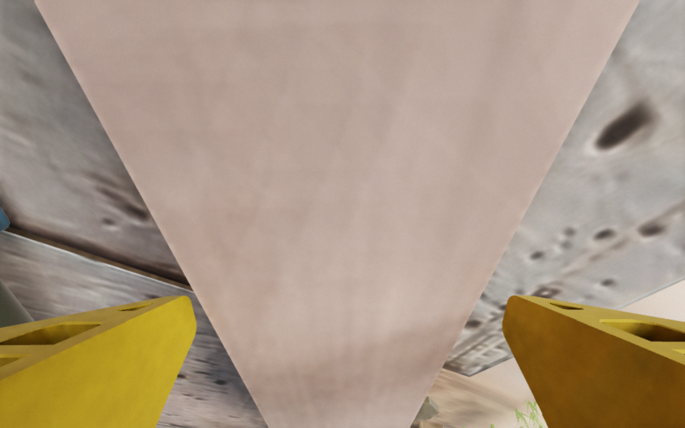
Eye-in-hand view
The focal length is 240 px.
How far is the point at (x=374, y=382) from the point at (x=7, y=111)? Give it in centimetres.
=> The distance is about 14.5 cm.
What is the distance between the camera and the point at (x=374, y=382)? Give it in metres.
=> Maybe 0.099 m.
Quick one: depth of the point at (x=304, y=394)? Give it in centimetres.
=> I'd estimate 10.9 cm.
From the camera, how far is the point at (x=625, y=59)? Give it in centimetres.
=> It's 5.3 cm away.
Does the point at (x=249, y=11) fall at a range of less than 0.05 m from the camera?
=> Yep.
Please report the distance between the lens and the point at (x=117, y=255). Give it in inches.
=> The camera is 3.7 in from the point at (x=117, y=255).
